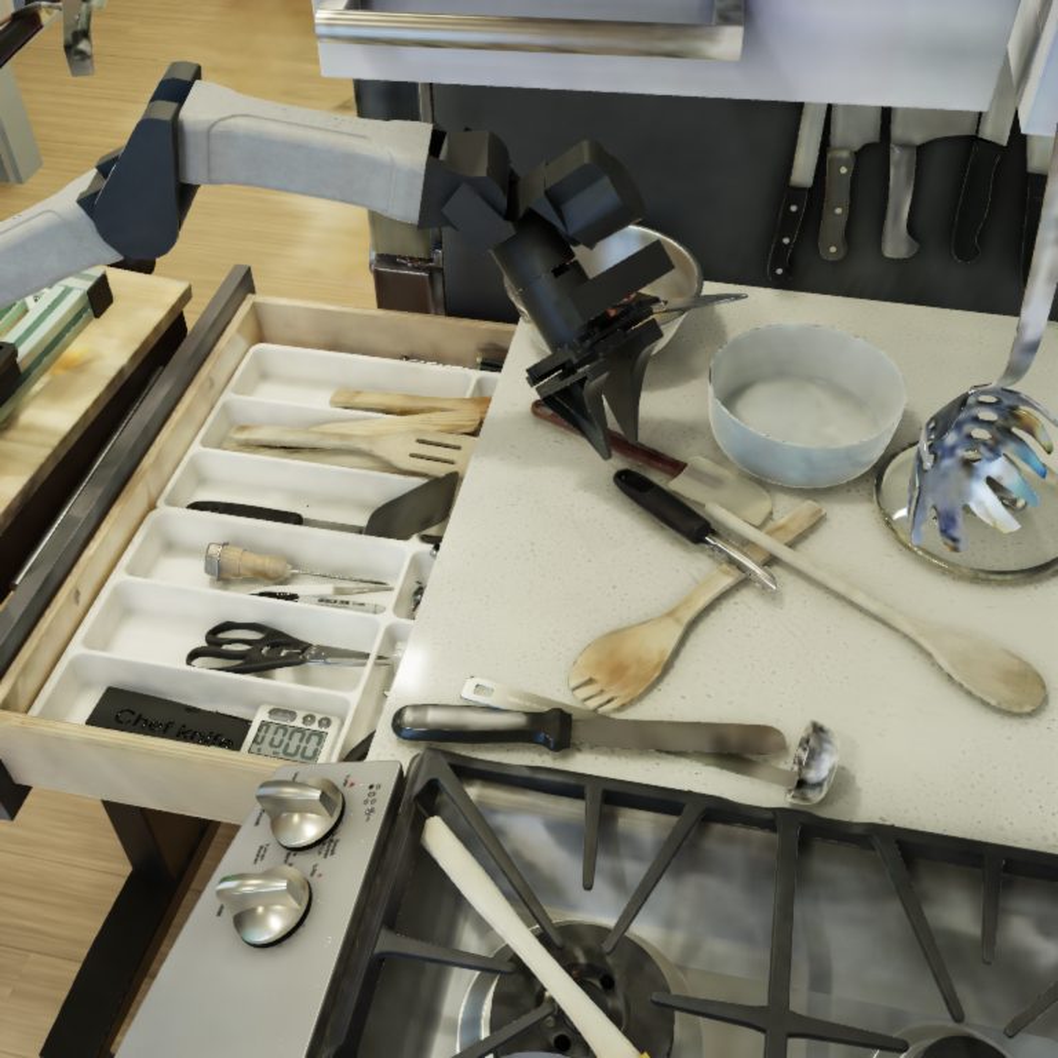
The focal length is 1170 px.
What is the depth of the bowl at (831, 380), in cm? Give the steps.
Physical span ≈ 17.7 cm
Opposite edges: (709, 405), (906, 405)
Apparent span = 906 - 709 = 197 px
Distance from the camera = focal length × physical span / apparent span = 1170 × 17.7 / 197 = 105.1 cm
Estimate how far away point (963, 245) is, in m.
1.172
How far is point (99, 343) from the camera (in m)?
1.252
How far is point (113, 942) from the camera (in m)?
1.554
